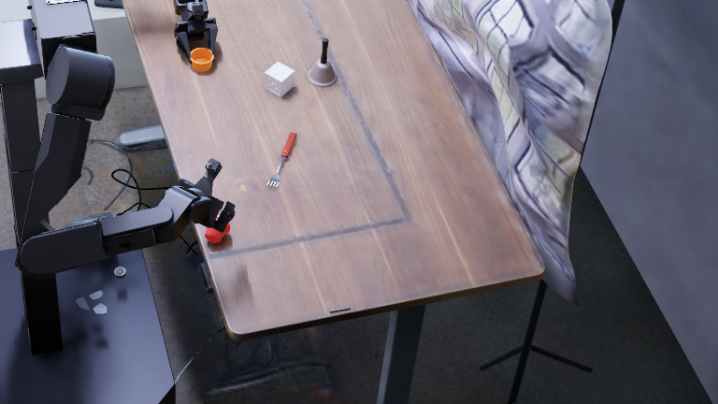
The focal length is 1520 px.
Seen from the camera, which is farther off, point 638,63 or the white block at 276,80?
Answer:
Point 638,63 is further away.
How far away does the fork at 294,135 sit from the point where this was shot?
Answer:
The camera is 12.0 feet from the fork at 294,135.
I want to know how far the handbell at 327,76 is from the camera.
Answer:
About 12.4 feet from the camera.
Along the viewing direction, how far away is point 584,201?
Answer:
15.8 feet.
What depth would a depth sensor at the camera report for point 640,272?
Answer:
Close to 15.2 feet.
